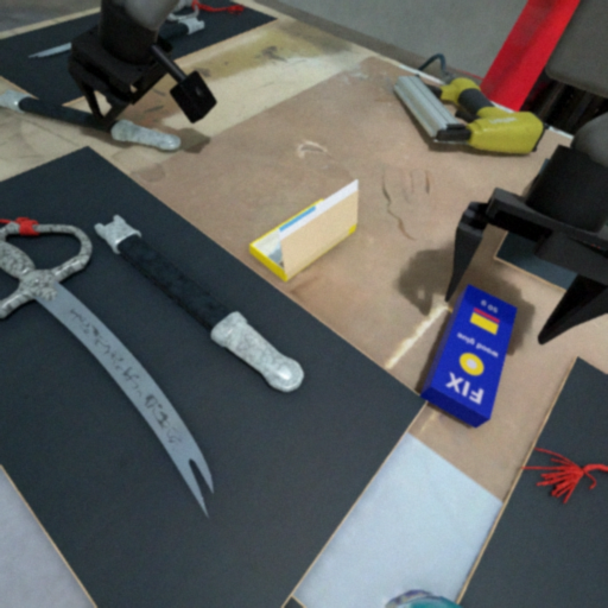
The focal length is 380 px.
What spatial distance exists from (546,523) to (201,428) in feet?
0.883

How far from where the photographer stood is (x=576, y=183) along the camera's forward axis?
0.259 meters

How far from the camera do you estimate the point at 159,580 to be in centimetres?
24.1

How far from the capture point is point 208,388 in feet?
1.040

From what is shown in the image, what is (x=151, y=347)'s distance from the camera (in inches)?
13.21

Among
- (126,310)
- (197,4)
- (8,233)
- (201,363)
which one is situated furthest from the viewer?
(197,4)

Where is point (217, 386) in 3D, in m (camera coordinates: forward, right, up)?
(0.319, -0.072, -0.069)

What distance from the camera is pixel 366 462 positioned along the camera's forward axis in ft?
0.956

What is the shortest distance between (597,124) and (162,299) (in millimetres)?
369

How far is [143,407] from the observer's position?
29.7 cm

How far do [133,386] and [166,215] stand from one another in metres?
0.213

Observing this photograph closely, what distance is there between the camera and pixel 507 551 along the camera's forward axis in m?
0.268

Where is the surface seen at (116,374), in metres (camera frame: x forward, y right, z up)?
(0.310, -0.153, -0.058)

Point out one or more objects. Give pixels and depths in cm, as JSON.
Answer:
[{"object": "yellow nail gun", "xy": [486, 119], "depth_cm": 54.9}, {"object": "open box", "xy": [312, 223], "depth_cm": 38.1}, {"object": "blue wood glue box", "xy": [468, 330], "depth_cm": 34.9}]

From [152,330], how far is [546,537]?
0.354m

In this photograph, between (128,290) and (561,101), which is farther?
(561,101)

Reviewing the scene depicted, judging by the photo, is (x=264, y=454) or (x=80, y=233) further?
(x=80, y=233)

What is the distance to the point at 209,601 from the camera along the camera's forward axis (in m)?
0.236
